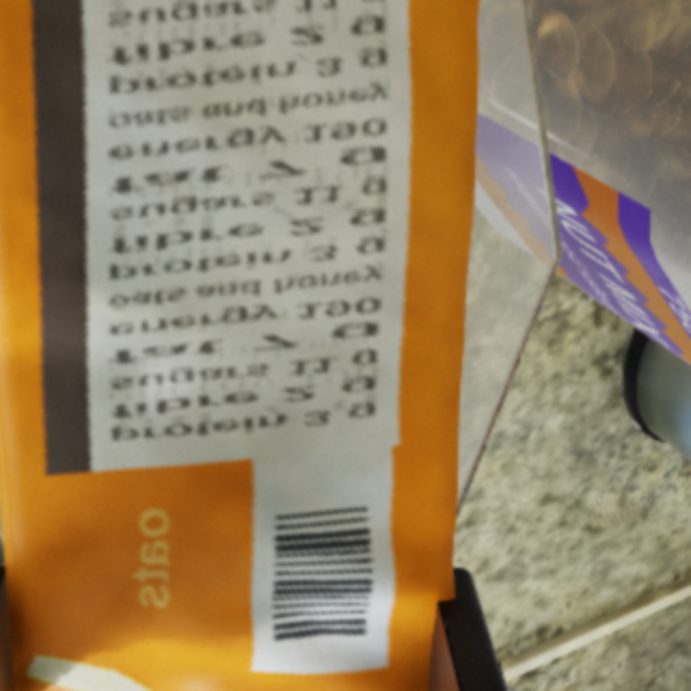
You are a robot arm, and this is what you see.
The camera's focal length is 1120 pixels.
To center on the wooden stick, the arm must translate right.
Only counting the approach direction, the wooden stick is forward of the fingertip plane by 10.4 inches.
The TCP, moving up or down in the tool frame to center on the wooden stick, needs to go 8.6 inches down.
